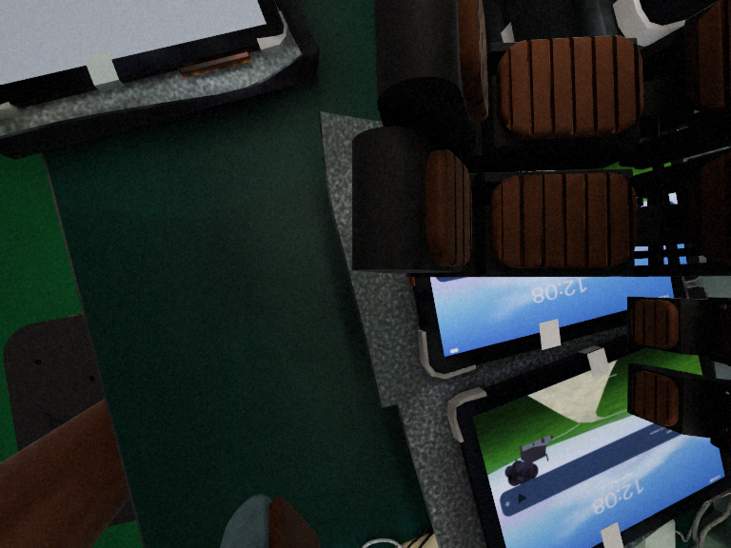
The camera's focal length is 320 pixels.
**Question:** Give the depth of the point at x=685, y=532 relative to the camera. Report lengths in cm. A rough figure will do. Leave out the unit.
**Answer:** 42

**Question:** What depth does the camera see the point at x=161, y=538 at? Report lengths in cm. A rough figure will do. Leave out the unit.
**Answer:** 30

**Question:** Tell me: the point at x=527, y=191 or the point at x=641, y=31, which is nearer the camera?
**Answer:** point at x=527, y=191

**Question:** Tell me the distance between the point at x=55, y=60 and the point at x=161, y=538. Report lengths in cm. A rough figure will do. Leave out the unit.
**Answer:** 41

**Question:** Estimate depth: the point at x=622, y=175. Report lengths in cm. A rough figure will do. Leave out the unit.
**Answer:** 6

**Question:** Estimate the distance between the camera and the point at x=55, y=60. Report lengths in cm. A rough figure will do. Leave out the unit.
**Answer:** 24

